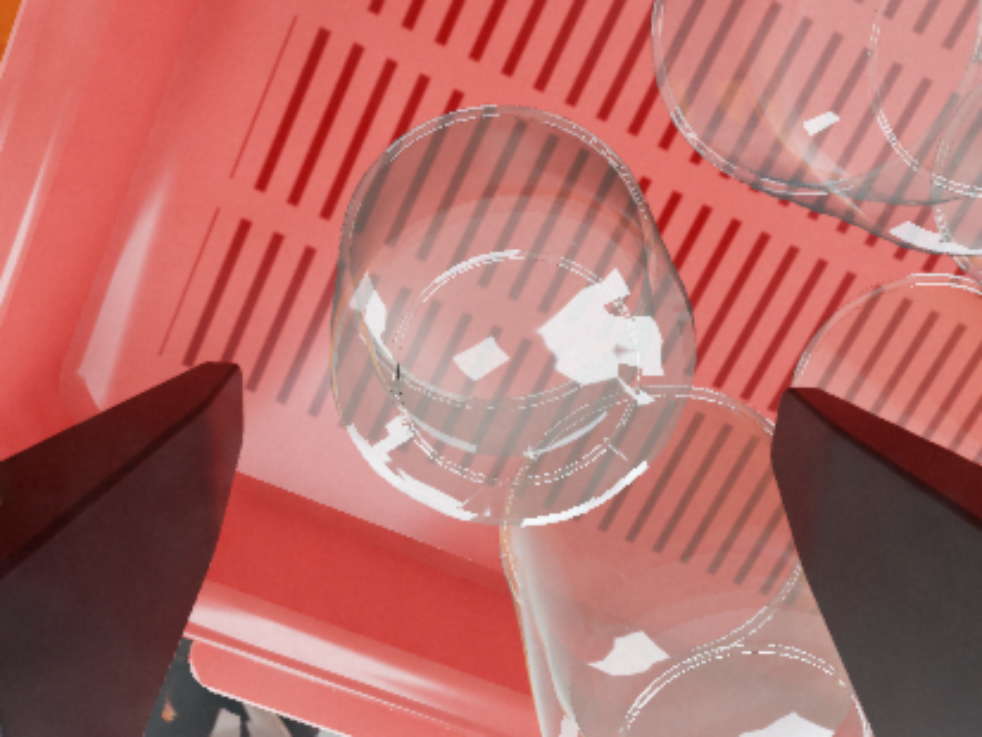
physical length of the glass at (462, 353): 62 millimetres
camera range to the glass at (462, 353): 114 millimetres
